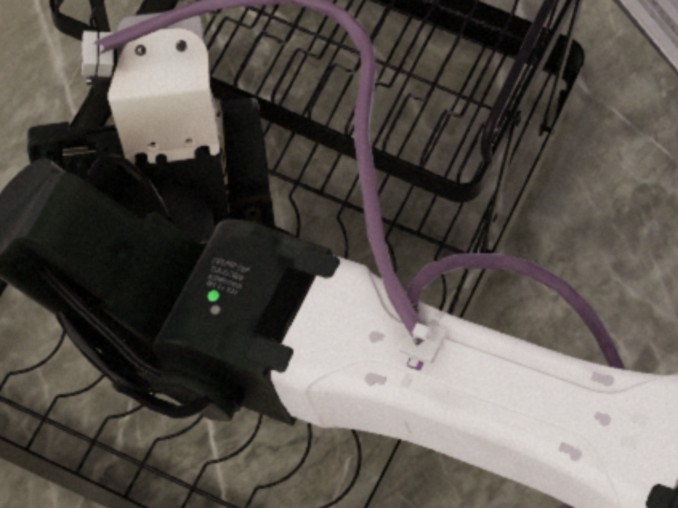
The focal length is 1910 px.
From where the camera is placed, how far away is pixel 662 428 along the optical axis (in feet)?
2.524

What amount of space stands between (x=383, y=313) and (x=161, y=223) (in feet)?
0.408

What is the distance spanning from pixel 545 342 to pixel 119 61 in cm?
43.1

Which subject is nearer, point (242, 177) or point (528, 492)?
point (242, 177)

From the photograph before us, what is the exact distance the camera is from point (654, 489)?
757 millimetres

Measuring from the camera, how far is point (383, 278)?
2.668 ft

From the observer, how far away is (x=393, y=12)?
4.432 feet

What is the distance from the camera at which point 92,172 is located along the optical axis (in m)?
0.942

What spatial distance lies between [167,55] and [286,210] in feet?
1.198

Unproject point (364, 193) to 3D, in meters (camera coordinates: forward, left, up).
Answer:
(0.832, -0.011, 0.026)

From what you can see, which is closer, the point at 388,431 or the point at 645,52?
the point at 388,431

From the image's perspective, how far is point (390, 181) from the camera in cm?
130.1

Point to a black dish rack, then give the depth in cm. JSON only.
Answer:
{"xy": [515, 29], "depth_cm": 128.5}

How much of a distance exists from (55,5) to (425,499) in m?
0.396

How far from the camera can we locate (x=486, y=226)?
3.849 feet

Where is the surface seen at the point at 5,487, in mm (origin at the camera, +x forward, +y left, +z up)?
(1217, 212, -149)

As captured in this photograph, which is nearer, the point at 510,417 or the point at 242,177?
the point at 510,417

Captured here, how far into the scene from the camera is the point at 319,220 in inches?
50.76
